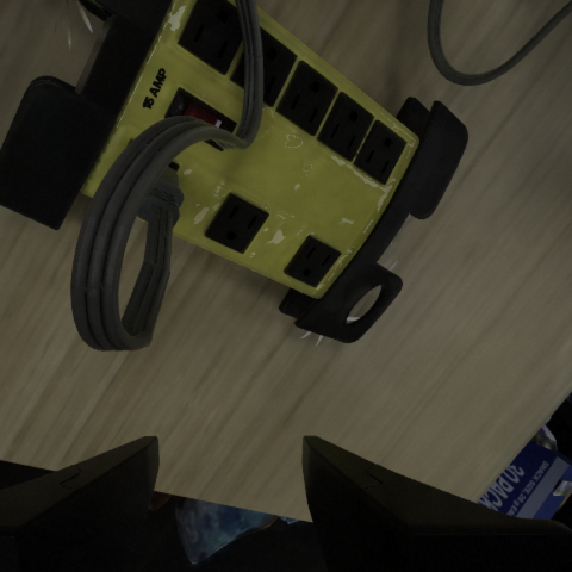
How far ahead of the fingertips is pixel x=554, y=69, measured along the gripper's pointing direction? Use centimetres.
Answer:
23.7
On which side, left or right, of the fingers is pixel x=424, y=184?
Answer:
right
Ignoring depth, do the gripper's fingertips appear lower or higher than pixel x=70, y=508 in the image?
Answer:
higher
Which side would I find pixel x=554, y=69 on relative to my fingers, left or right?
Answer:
right
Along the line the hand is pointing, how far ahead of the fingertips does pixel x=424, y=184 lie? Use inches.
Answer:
6.6
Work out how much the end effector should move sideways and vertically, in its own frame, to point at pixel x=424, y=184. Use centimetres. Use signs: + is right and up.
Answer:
11.4, 7.6
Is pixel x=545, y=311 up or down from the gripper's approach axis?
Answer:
down
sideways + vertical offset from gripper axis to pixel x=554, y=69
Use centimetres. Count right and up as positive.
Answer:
22.6, 15.5
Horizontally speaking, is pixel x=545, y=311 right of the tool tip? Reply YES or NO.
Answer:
YES
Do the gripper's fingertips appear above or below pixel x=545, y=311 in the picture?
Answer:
below
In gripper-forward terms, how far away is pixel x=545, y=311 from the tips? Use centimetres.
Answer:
31.0
